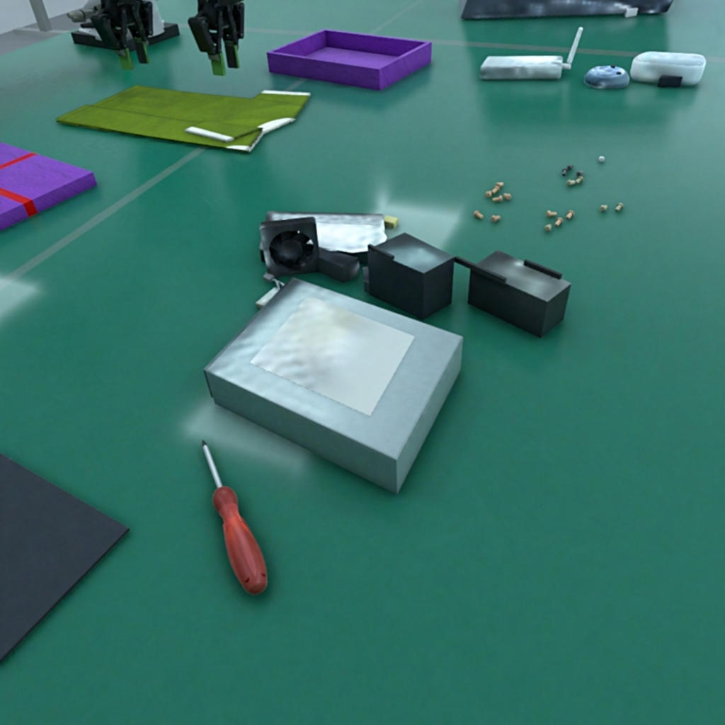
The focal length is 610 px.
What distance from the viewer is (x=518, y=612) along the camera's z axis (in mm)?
394

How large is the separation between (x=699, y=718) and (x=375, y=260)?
1.481ft

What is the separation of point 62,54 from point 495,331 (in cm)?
141.4

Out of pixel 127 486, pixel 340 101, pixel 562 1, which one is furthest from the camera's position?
pixel 562 1

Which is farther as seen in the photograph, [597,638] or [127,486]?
[127,486]

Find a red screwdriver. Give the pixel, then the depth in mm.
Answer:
(256, 581), 400 mm

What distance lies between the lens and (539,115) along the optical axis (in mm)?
1040

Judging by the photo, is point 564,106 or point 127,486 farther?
point 564,106

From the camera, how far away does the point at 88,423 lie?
1.770 ft

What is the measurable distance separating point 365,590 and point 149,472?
20.3cm

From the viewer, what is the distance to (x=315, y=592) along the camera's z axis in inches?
16.19

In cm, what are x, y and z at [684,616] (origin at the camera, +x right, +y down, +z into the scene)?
(20.3, 16.0, 38.8)

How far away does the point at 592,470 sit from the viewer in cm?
47.7

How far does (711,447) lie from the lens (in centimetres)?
48.8

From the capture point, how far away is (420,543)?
435 mm

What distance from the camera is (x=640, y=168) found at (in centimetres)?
87.2

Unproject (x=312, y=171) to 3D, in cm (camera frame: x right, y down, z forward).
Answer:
(-7.4, -28.3, 91.3)

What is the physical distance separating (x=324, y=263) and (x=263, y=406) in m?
0.24

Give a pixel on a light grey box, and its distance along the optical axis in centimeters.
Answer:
[382,402], 48.3 centimeters

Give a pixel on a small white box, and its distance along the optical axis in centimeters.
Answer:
(660, 68), 110.9 centimeters

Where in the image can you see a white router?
(550, 71)
